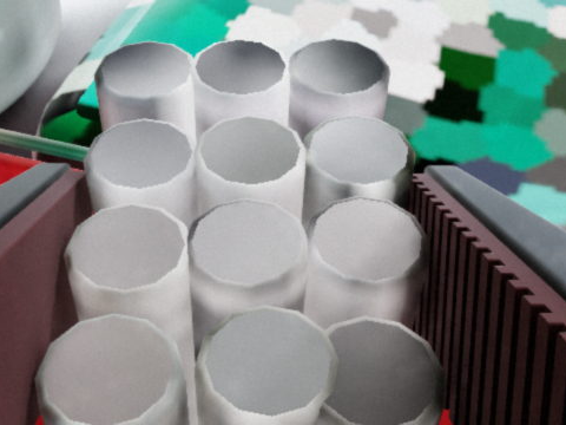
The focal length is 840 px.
the surface at (x=517, y=168) distance from viewpoint (millimetres) = 184
spatial distance the surface at (x=541, y=167) to the surface at (x=276, y=363) (millimetres) = 113
front-most of the surface at (x=181, y=124), the surface at (x=390, y=261) = surface at (x=390, y=261)
distance from camera to the surface at (x=311, y=306) (millimetres) = 106
depth to the surface at (x=541, y=167) (millimetres) = 183
camera depth of the surface at (x=143, y=139) (millimetres) = 114
est. distance the surface at (x=390, y=261) to the surface at (x=143, y=139) (millimetres) = 38
camera range to the surface at (x=276, y=363) (millimetres) = 90
